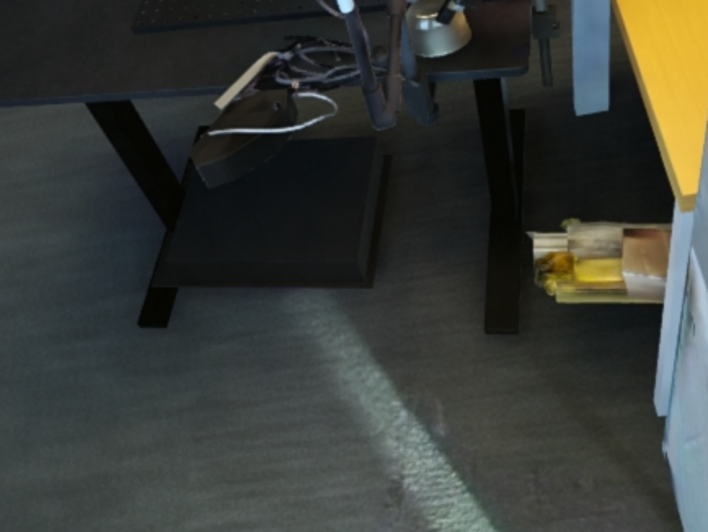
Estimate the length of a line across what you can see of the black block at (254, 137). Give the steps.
Real size ≈ 10.1 cm
Edge pixels: (232, 102), (268, 159)
Size in pixels = √((268 - 232)² + (159 - 102)²) = 67 px
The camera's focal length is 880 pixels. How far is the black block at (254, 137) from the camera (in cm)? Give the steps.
Distance = focal length × real size / size in pixels = 880 × 10.1 / 67 = 132.7 cm
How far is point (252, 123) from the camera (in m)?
1.245
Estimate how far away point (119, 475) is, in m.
1.854
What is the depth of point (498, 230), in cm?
194.3
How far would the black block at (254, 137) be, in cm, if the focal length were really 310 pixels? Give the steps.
Distance = focal length × real size / size in pixels = 310 × 10.1 / 67 = 46.7 cm
